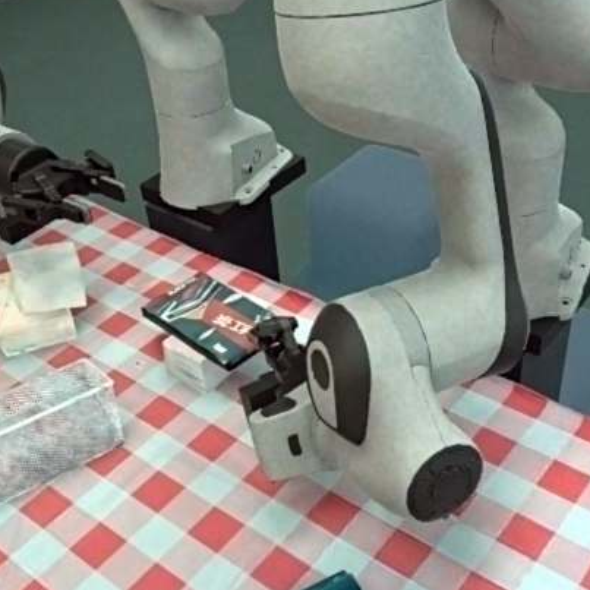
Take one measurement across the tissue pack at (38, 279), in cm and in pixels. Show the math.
Physical span ≈ 8.5 cm
Edges: (14, 285), (81, 271)
Apparent span = √((81 − 14)² + (285 − 271)²) = 68 px
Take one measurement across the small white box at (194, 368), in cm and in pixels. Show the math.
Physical span ≈ 7.5 cm
Edges: (164, 350), (219, 383)
Apparent span = √((219 − 164)² + (383 − 350)²) = 64 px
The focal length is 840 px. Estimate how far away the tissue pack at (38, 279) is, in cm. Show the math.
Depth = focal length × physical span / apparent span = 840 × 8.5 / 68 = 105.0 cm
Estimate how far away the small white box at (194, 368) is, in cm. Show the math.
Depth = focal length × physical span / apparent span = 840 × 7.5 / 64 = 98.4 cm
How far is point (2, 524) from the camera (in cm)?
84.3
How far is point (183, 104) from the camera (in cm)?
116.8
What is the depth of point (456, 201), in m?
0.630
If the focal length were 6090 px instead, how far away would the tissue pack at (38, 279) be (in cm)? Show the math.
Depth = focal length × physical span / apparent span = 6090 × 8.5 / 68 = 761.2 cm
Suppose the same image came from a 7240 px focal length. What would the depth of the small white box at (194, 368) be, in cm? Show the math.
Depth = focal length × physical span / apparent span = 7240 × 7.5 / 64 = 848.4 cm
